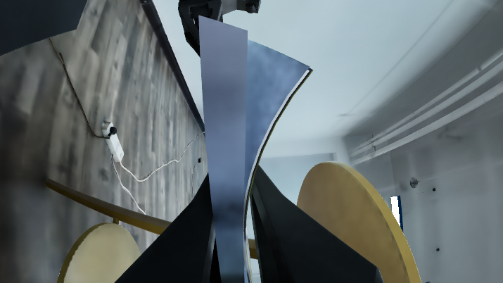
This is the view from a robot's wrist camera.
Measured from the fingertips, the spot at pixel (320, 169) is 37.0 cm away.
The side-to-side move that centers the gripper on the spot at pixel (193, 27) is 4.9 cm left.
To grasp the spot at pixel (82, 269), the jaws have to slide left.
